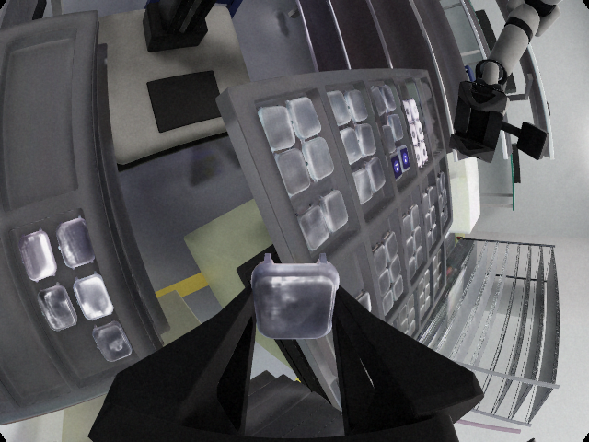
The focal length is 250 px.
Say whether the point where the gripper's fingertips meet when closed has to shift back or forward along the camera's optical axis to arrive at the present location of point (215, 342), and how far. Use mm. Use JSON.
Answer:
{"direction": "back", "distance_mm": 54}

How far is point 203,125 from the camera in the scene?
2.029 feet

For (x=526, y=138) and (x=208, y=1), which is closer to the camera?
(x=526, y=138)

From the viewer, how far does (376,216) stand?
33.8 cm

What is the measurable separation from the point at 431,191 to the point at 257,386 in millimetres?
504

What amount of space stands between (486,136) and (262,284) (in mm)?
342

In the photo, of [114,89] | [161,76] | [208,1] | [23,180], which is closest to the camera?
[23,180]

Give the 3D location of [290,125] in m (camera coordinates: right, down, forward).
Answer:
(-0.004, -0.097, 0.243)

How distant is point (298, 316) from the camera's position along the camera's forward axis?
10.6 centimetres

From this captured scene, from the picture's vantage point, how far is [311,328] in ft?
0.36

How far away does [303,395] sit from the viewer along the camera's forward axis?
27.2cm

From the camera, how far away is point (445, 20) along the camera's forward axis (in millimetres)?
785

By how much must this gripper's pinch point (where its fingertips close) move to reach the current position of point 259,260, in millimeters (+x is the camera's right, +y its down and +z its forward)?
(-50, 23, 246)

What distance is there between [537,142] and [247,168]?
14.51 inches

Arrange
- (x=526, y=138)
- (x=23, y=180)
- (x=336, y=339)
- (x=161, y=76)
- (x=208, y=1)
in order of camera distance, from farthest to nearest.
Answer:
(x=161, y=76) > (x=208, y=1) > (x=526, y=138) > (x=23, y=180) > (x=336, y=339)

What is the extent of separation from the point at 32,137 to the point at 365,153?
0.41 m

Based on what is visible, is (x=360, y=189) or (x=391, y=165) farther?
(x=391, y=165)

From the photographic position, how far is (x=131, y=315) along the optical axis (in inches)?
8.22

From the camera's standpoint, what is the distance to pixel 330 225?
28.9 centimetres

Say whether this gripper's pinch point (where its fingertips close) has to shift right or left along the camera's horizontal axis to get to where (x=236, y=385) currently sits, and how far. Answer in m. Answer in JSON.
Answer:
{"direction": "left", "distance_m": 0.022}

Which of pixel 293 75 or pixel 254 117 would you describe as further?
pixel 293 75

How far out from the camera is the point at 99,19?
14.64 inches

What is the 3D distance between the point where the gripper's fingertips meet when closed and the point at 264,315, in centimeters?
1.6

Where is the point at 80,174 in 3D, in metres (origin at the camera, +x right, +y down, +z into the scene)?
(-0.202, -0.044, 0.172)

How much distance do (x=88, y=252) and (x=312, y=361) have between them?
1.068 feet

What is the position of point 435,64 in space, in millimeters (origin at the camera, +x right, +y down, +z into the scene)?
(426, -471, 567)
